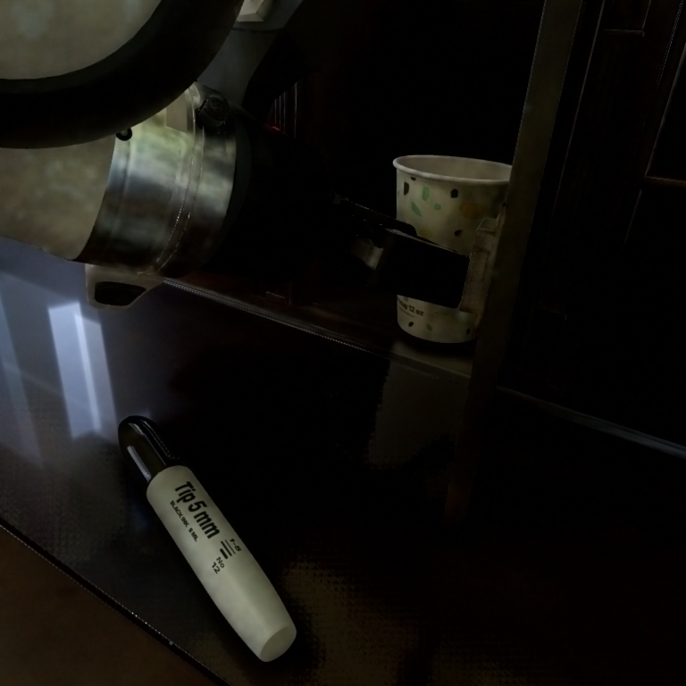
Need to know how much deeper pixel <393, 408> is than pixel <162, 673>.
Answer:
140 millimetres.
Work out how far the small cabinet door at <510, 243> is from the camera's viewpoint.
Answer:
171 millimetres.
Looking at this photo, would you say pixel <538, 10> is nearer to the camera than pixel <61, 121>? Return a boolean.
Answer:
False
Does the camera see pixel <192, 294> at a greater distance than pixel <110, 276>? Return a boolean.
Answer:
True
